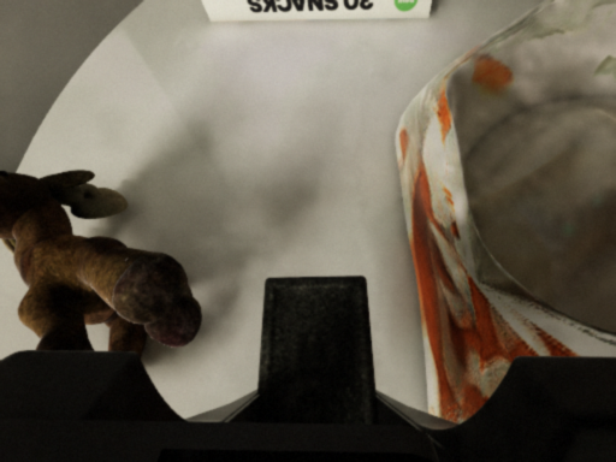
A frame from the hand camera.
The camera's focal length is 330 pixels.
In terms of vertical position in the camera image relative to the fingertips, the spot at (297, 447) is further down.
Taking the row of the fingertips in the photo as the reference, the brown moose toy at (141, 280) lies above it.
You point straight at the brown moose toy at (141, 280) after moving 3.2 in to the left and 1.8 in up.
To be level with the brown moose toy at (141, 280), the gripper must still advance 0.9 in.
